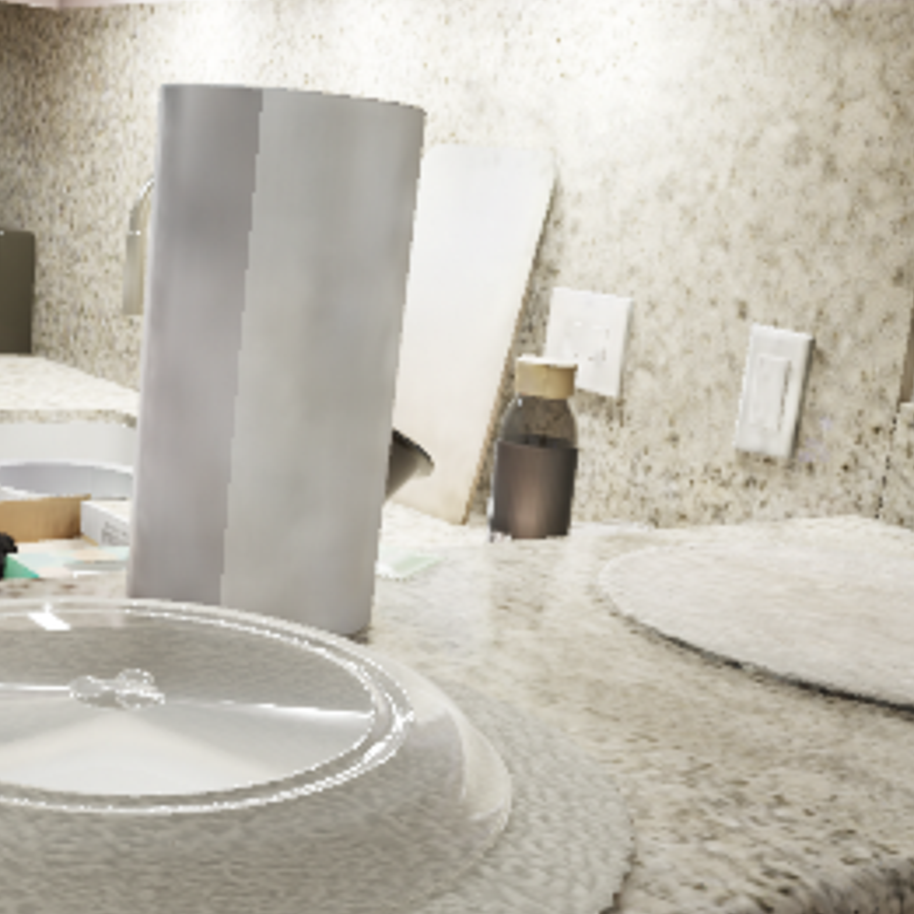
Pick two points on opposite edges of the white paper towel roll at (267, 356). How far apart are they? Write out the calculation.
Physical size ≈ 13.6 cm
Edges: (143, 343), (398, 371)
Size in pixels = √((398 − 143)² + (371 − 343)²) = 257 px
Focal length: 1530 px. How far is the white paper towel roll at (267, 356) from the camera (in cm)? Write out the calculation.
Distance from the camera = focal length × physical size ÷ size in pixels = 1530 × 13.6 ÷ 257 = 81.0 cm
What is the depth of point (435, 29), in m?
1.766
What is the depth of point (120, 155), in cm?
240.7
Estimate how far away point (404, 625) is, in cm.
87.8
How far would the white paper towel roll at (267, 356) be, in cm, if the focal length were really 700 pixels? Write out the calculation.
Distance from the camera = focal length × physical size ÷ size in pixels = 700 × 13.6 ÷ 257 = 37.0 cm
